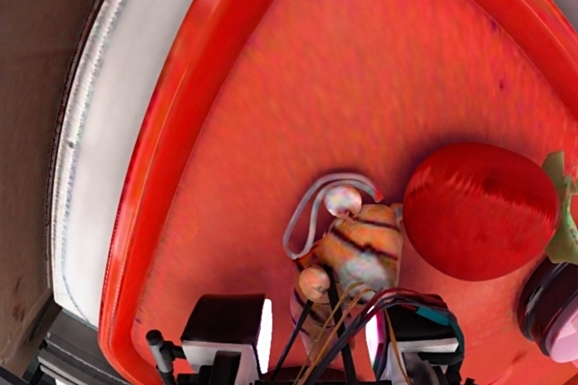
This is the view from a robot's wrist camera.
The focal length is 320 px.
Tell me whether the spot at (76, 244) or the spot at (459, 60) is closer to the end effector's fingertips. spot at (459, 60)
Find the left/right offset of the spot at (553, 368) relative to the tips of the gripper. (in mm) right by 210
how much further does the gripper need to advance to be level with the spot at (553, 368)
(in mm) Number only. 14
